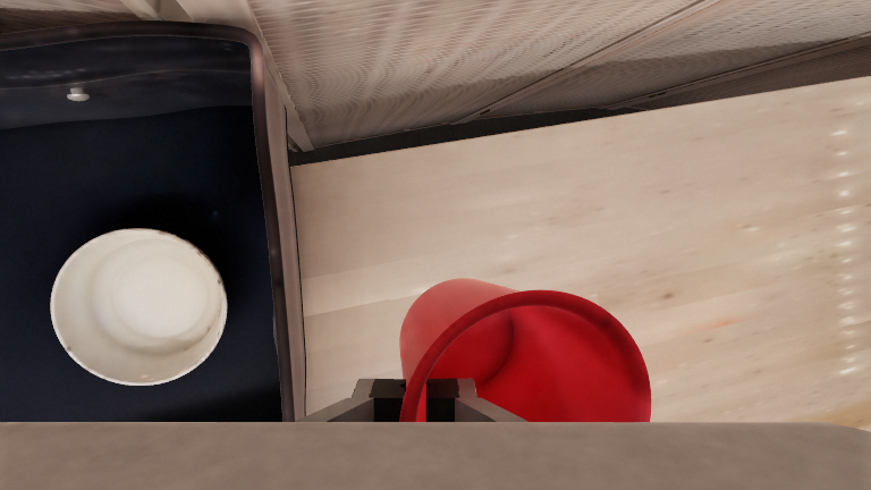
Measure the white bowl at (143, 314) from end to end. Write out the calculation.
Actual span ≈ 11.1 cm
Edges: (138, 228), (138, 385)
Span in pixels = 385 - 228 = 157 px
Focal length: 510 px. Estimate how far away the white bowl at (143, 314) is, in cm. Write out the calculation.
Depth = focal length · actual span / span in pixels = 510 · 11.1 / 157 = 36.1 cm
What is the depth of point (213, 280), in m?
0.399
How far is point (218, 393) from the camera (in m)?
0.421
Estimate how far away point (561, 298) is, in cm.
14.3
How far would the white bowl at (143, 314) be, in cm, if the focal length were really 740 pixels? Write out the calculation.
Depth = focal length · actual span / span in pixels = 740 · 11.1 / 157 = 52.3 cm
